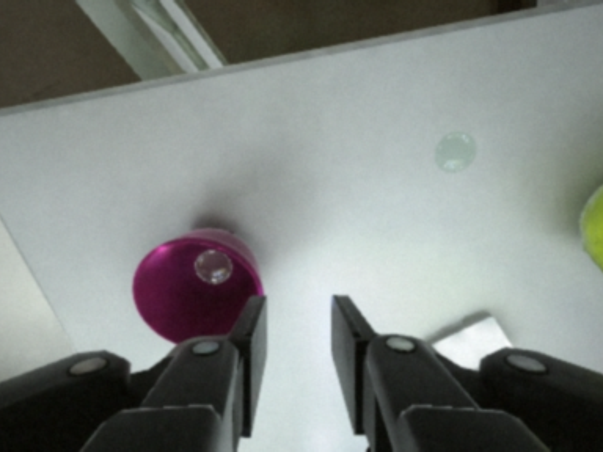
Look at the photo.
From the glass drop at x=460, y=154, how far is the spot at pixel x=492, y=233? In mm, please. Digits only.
54

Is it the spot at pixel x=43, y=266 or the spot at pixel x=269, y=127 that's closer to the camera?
spot at pixel x=269, y=127

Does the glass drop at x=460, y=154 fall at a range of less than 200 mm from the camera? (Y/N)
Y

